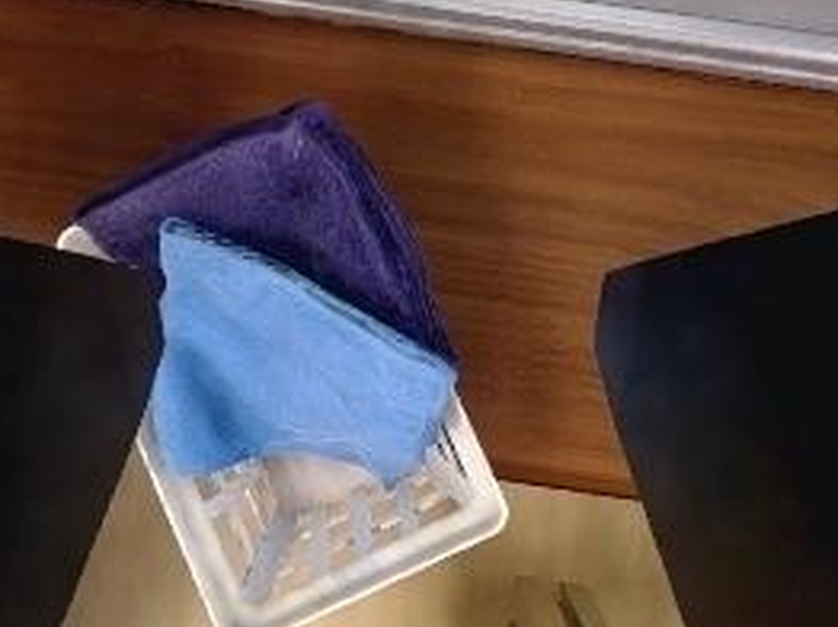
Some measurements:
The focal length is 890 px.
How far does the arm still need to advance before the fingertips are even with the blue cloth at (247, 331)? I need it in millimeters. 131 millimetres
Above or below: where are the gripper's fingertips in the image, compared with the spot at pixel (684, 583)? above
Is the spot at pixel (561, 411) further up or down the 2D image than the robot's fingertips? down
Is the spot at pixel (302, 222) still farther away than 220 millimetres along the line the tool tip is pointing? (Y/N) N
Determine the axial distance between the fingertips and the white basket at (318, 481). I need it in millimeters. 146 millimetres
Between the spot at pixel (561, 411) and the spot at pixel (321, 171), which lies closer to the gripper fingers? the spot at pixel (321, 171)
